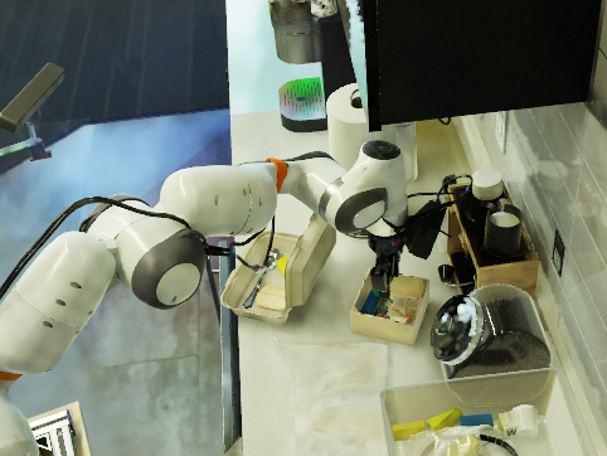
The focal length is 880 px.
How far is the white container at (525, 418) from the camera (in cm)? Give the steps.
True size ≈ 5.9 cm
Opposite edges: (523, 404), (530, 438)
Apparent size = √((530 - 523)² + (438 - 404)²) = 35 px
Depth = focal length × true size / apparent size = 880 × 5.9 / 35 = 148.3 cm
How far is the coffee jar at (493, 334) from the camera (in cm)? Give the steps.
True size ≈ 16.0 cm
Opposite edges: (488, 284), (498, 373)
Apparent size = √((498 - 488)² + (373 - 284)²) = 90 px
Depth = focal length × true size / apparent size = 880 × 16.0 / 90 = 156.4 cm
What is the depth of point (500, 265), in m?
1.657
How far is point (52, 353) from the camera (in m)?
1.209
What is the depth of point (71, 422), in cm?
163.9
